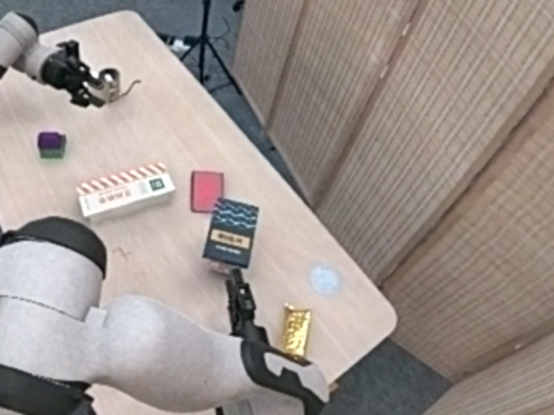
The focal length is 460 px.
width across the dark box at (241, 227) (centimetres)	9.6
